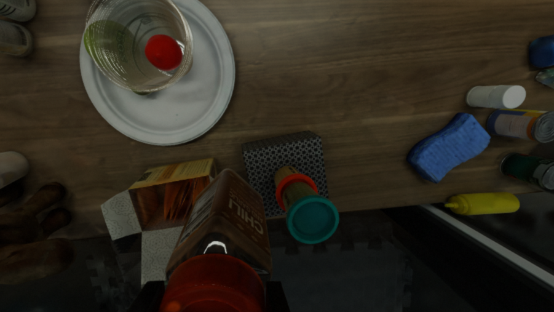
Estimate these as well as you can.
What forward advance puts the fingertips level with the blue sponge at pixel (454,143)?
25.9 centimetres or so.

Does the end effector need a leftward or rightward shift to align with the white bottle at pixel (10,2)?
For the white bottle at pixel (10,2), it's left.

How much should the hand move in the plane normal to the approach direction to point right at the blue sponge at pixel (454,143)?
Aligning the claw with the blue sponge at pixel (454,143) in the gripper frame takes 35.2 centimetres to the right and 6.3 centimetres up.

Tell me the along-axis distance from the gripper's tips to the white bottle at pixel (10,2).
18.9 centimetres along the approach axis.

